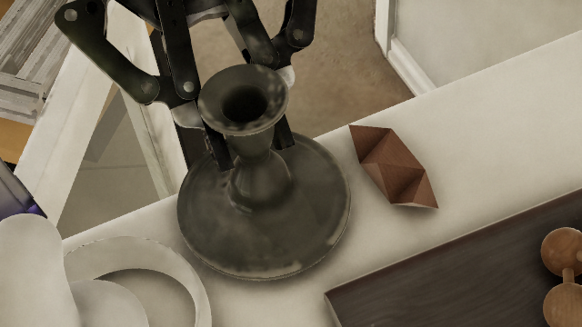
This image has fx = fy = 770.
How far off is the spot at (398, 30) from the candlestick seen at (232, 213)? About 1708 mm
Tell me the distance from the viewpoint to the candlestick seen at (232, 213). About 408 mm
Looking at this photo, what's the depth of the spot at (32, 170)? About 643 mm
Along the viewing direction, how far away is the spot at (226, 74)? About 363 mm
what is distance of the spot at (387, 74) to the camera About 2097 mm
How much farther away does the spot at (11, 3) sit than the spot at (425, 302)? About 669 mm
